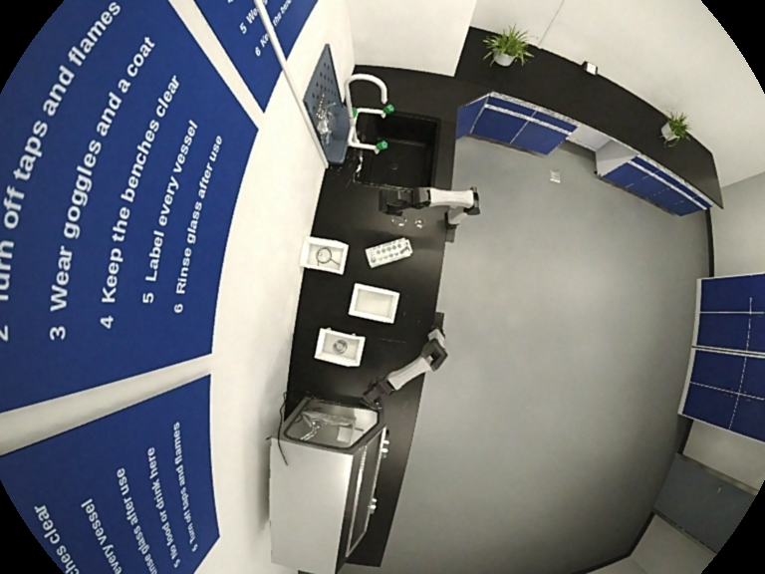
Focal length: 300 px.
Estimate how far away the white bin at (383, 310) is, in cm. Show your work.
Actual span ≈ 23.0 cm
Edges: (352, 298), (396, 308)
Span in pixels = √((396 - 352)² + (308 - 298)²) = 45 px
Distance from the camera = focal length · actual span / span in pixels = 300 · 23.0 / 45 = 153.3 cm
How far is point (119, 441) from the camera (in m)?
0.336
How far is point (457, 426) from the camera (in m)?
2.280
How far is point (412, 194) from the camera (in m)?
1.157
